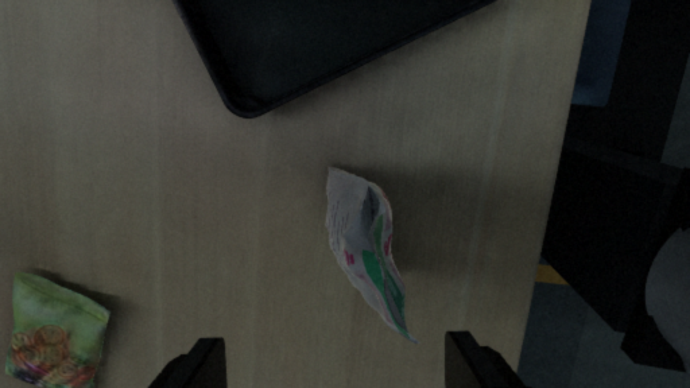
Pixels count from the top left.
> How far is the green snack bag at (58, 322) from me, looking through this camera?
I'd estimate 16.3 in.
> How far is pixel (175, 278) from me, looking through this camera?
I'd estimate 16.6 in.
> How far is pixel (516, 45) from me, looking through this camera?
I'd estimate 14.1 in.
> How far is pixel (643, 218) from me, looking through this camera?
I'd estimate 15.7 in.
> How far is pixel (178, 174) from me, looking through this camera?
I'd estimate 15.7 in.
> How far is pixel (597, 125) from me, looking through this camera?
I'd estimate 39.6 in.
